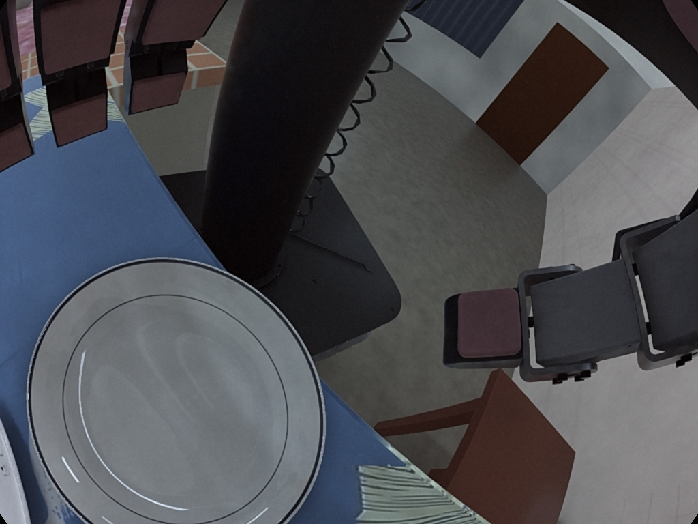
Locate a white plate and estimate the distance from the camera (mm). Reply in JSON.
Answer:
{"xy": [193, 379], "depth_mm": 148}

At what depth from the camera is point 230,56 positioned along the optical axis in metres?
0.255

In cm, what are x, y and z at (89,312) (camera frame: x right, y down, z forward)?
(-15.2, 3.0, 12.6)

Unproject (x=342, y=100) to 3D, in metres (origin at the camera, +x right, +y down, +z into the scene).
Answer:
(-0.007, -0.181, 0.300)

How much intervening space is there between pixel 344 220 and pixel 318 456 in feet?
2.296

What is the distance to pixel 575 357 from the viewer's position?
2.66 inches

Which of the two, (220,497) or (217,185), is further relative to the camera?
(217,185)

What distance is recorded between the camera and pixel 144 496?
9.5cm

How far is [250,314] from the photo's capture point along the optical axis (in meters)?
0.174

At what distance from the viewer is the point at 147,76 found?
0.083 metres

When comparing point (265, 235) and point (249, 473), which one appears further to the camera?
point (265, 235)

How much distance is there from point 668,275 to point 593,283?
26mm

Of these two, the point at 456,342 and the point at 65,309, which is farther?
the point at 65,309

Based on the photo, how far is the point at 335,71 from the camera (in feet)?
0.832

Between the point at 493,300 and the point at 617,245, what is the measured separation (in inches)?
1.91

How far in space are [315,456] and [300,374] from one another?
0.049 m

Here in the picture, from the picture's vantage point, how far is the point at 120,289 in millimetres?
142

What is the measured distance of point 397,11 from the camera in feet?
0.725
